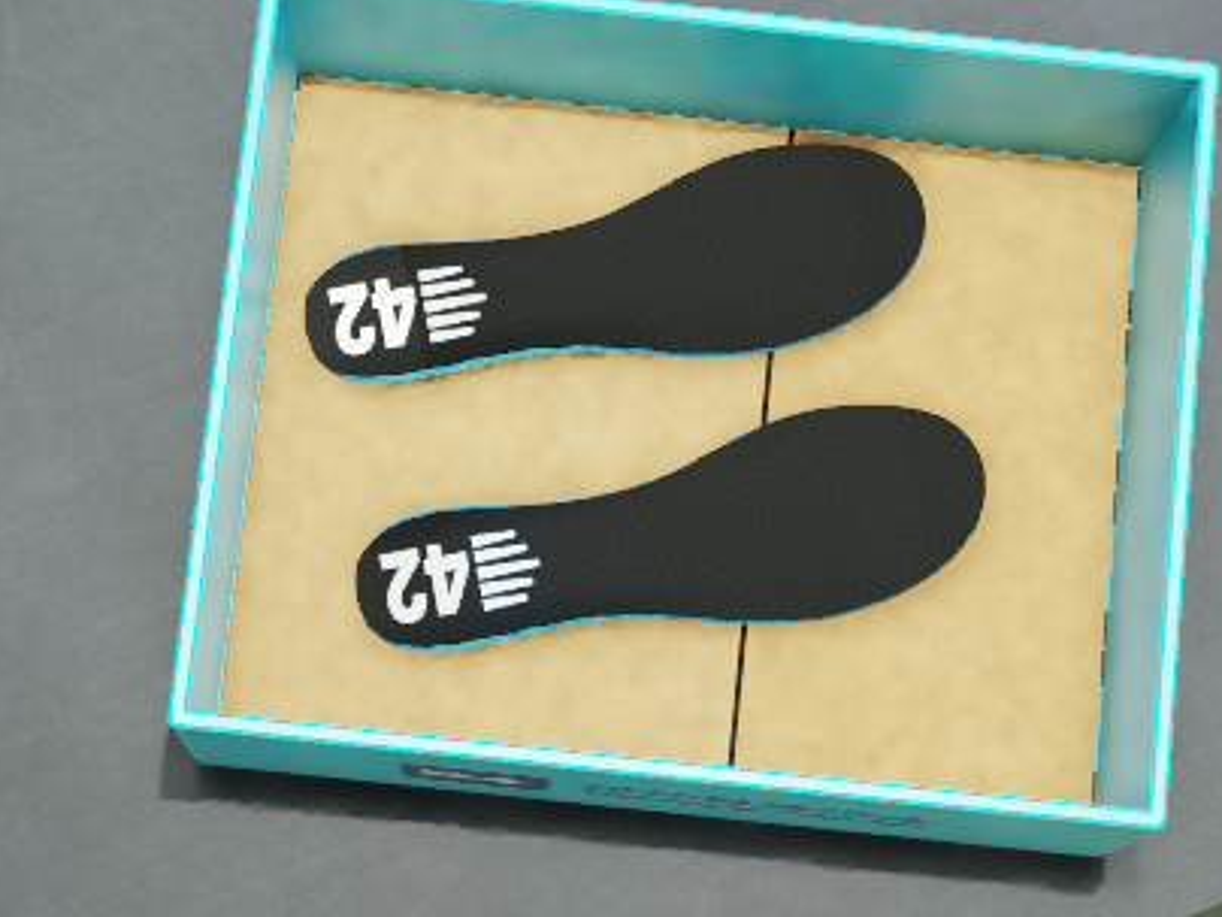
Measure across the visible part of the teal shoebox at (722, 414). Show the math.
Physical span: about 38.1 cm
Edge pixels: (214, 358), (1191, 467)
Apparent span = sqrt((1191 - 214)^2 + (467 - 358)^2) = 983 px
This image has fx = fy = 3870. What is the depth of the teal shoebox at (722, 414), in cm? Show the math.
Distance = focal length * physical span / apparent span = 3870 * 38.1 / 983 = 150.0 cm
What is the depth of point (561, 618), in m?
1.56
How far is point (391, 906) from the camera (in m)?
1.55
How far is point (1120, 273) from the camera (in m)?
1.62
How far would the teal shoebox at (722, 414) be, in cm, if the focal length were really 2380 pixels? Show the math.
Distance = focal length * physical span / apparent span = 2380 * 38.1 / 983 = 92.2 cm
